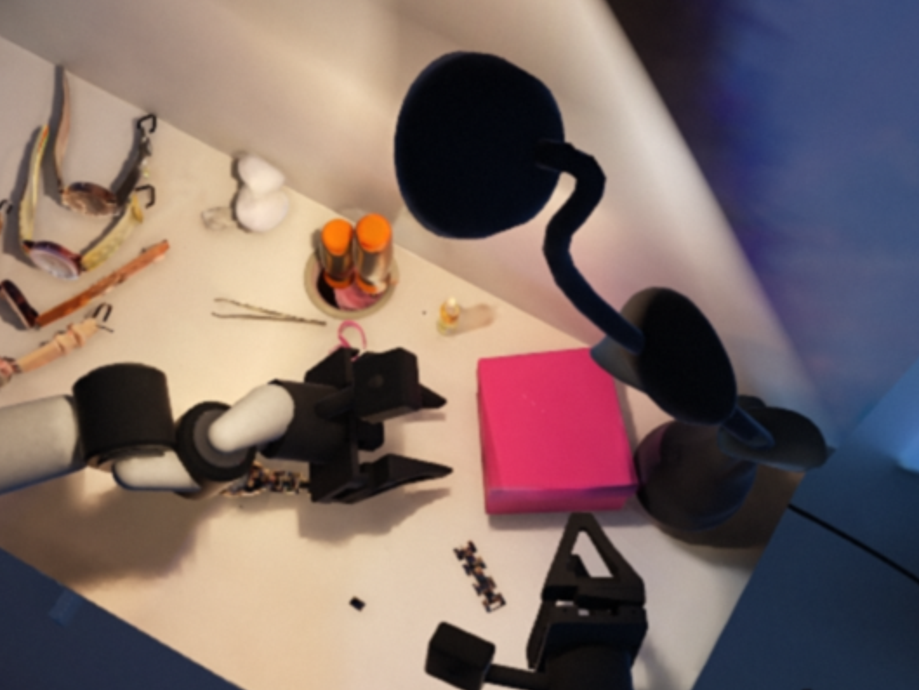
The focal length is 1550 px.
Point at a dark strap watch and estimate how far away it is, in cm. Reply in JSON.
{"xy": [73, 197], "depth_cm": 124.3}
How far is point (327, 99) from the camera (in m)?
1.10
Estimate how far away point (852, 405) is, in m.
1.09
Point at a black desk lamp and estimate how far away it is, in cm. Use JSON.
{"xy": [478, 127], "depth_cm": 71.0}
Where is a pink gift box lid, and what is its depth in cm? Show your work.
Pixel: (555, 440)
Opposite edges: (550, 351), (563, 498)
Span in the image = sqrt((563 - 550)**2 + (498 - 351)**2) = 148 px
Real span ~ 11.1 cm
Depth = focal length * real span / span in the image = 1550 * 11.1 / 148 = 116.2 cm
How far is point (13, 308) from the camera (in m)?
1.24
